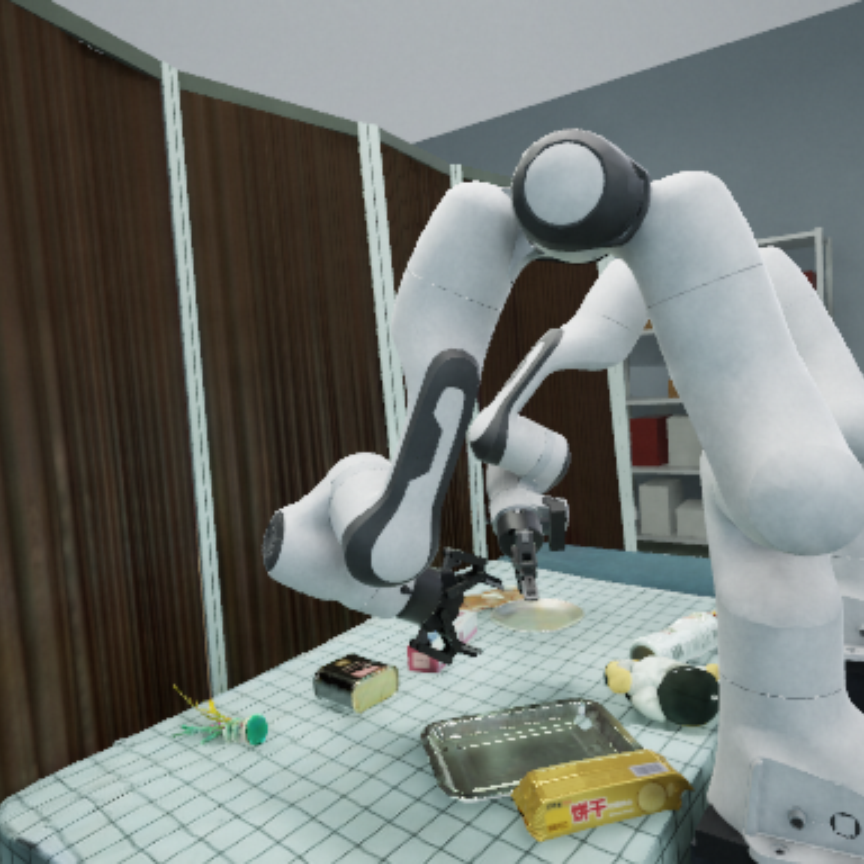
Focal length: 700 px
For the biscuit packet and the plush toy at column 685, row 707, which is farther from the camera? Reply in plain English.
Between the biscuit packet and the plush toy at column 685, row 707, the greater distance from the camera belongs to the plush toy.
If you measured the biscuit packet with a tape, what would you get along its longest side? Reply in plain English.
The object referred to as the biscuit packet is roughly 17.5 cm long.
